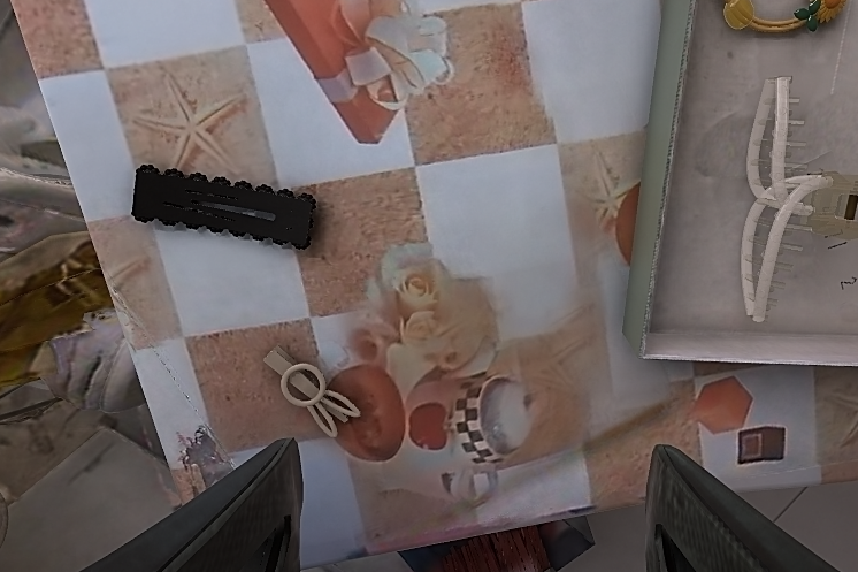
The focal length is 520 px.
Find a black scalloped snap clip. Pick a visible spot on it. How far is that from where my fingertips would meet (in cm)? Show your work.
Where the fingertips would meet: at (471, 475), depth ≈ 9.2 cm
Black scalloped snap clip: at (147, 207), depth ≈ 24.4 cm
Ahead = object depth - fingertip depth = 24.4 - 9.2 = 15.2 cm
Right of the fingertips ≈ -15.3 cm
Down from the fingertips ≈ -5.4 cm
Straight-line distance = √(ahead² + right² + down²) = √(15.2² + (-15.3)² + (-5.4)²) = 22.2 cm
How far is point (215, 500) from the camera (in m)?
0.07
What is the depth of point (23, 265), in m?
0.56
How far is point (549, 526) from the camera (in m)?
0.91
